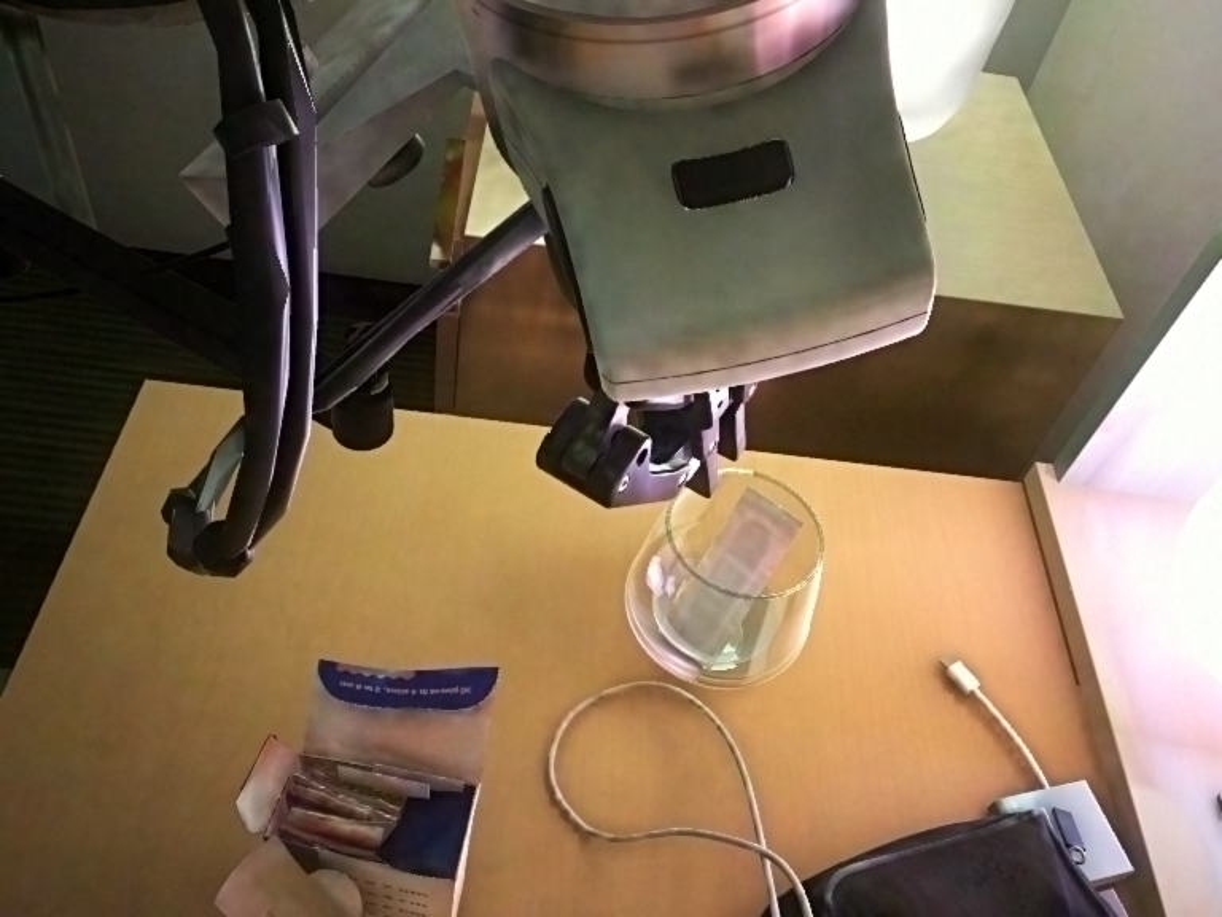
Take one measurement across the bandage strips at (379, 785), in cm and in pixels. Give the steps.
Actual span ≈ 3.5 cm
Opposite edges: (339, 776), (429, 796)
Span in pixels = √((429 − 339)² + (796 − 776)²) = 92 px
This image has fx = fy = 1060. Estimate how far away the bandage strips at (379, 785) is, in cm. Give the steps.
Distance from the camera = focal length × actual span / span in pixels = 1060 × 3.5 / 92 = 40.3 cm
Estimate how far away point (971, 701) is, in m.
0.57
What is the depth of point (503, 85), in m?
0.20
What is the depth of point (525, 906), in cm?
47.4
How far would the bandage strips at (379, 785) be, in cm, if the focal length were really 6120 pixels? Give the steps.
Distance from the camera = focal length × actual span / span in pixels = 6120 × 3.5 / 92 = 232.8 cm
